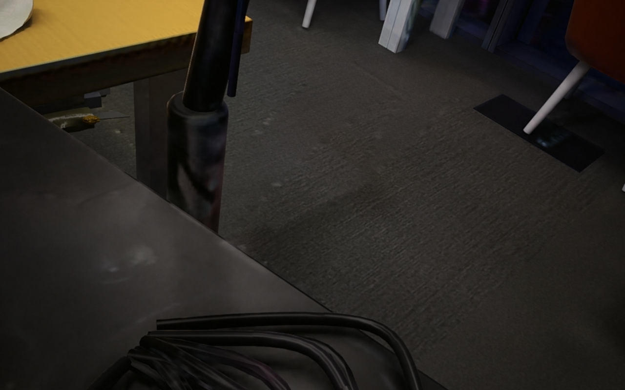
Question: Depth difference? pixel (x=388, y=107) vs. pixel (x=471, y=228). Use centimetres.
Answer: About 42 cm further away.

Question: Depth difference? pixel (x=345, y=231) vs. pixel (x=41, y=118). Use centimetres.
Answer: About 110 cm further away.

Question: Depth difference? pixel (x=447, y=287) vs. pixel (x=168, y=125). Use centimetres.
Answer: About 107 cm further away.

Question: Under 12 cm from the camera, pixel (x=207, y=178)? (yes/no)
Answer: no

Question: How much distance lies between pixel (x=168, y=125) and pixel (x=447, y=287), point to point? Use centimetres.
Answer: ~117 cm

Question: Please give distance of pixel (x=388, y=107) from pixel (x=207, y=178). Use centimetres.
Answer: Approximately 172 cm.

Question: Measure the straight-line distance from pixel (x=471, y=228) to pixel (x=41, y=118). Use centimetres.
Answer: Straight line: 135 cm.

